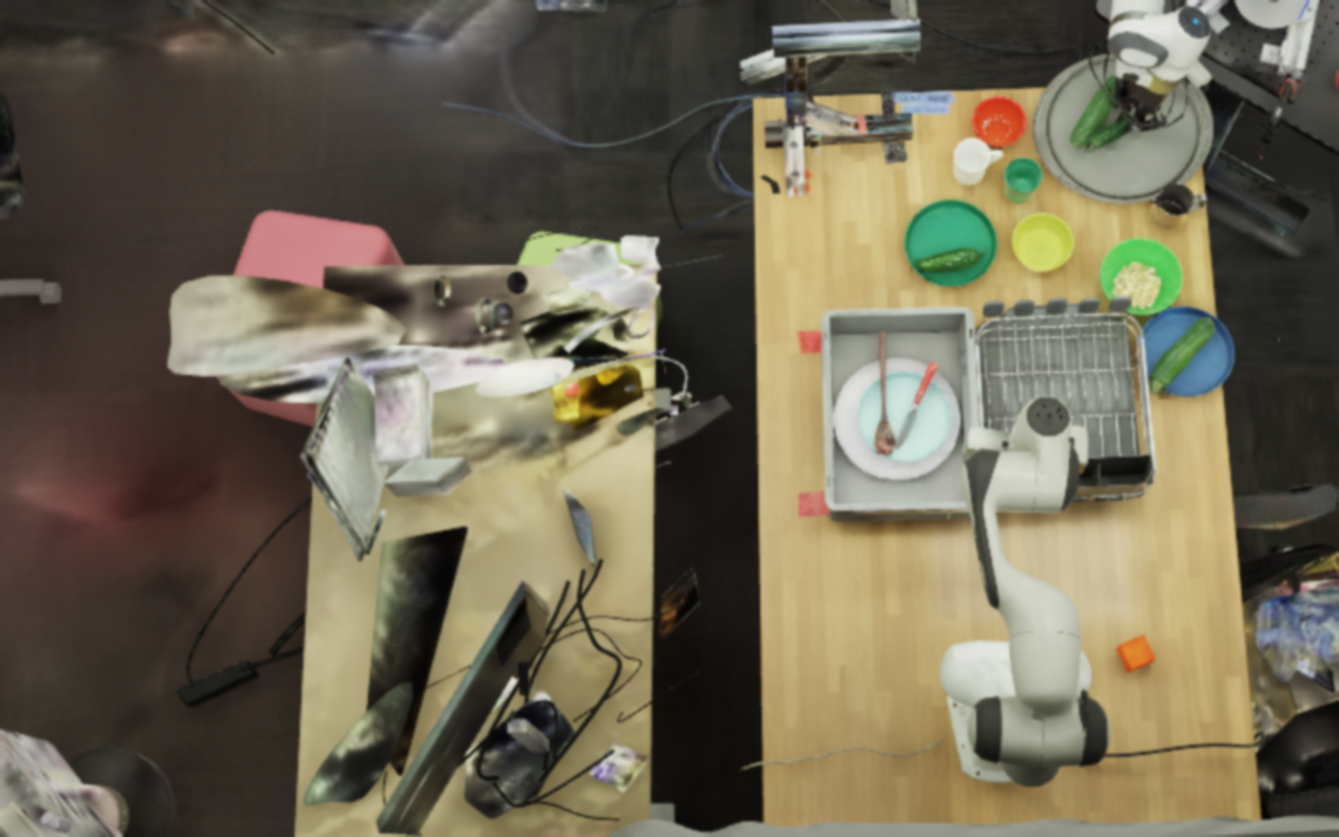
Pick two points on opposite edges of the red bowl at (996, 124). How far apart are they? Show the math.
True size ≈ 11.1 cm
Edges: (980, 103), (1018, 140)
Apparent size = sqrt((1018 - 980)^2 + (140 - 103)^2) = 53 px
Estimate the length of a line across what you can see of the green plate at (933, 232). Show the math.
True size ≈ 18.4 cm
Edges: (919, 275), (983, 211)
Apparent size = sqrt((983 - 919)^2 + (275 - 211)^2) = 91 px
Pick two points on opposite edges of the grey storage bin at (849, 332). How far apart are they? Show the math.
True size ≈ 40.7 cm
Edges: (898, 308), (903, 519)
Apparent size = sqrt((903 - 898)^2 + (519 - 308)^2) = 211 px
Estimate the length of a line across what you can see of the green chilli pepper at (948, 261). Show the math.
True size ≈ 13.5 cm
Edges: (919, 267), (984, 254)
Apparent size = sqrt((984 - 919)^2 + (267 - 254)^2) = 66 px
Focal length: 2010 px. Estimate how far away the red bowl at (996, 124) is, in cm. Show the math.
Distance from the camera = focal length * true size / apparent size = 2010 * 11.1 / 53 = 421.0 cm
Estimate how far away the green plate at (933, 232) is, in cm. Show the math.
Distance from the camera = focal length * true size / apparent size = 2010 * 18.4 / 91 = 406.4 cm
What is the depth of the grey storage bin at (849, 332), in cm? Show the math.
Distance from the camera = focal length * true size / apparent size = 2010 * 40.7 / 211 = 387.7 cm
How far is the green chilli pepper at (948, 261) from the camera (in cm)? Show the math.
Distance from the camera = focal length * true size / apparent size = 2010 * 13.5 / 66 = 411.1 cm
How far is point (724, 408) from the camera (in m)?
4.032
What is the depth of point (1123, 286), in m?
3.977
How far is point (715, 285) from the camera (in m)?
4.850
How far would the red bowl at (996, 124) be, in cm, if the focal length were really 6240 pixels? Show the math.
Distance from the camera = focal length * true size / apparent size = 6240 * 11.1 / 53 = 1306.9 cm
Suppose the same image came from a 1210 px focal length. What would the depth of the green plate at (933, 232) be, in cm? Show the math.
Distance from the camera = focal length * true size / apparent size = 1210 * 18.4 / 91 = 244.7 cm
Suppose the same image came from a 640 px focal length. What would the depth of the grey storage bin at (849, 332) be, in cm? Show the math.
Distance from the camera = focal length * true size / apparent size = 640 * 40.7 / 211 = 123.5 cm
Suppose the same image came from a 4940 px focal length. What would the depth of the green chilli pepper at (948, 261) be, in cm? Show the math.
Distance from the camera = focal length * true size / apparent size = 4940 * 13.5 / 66 = 1010.5 cm
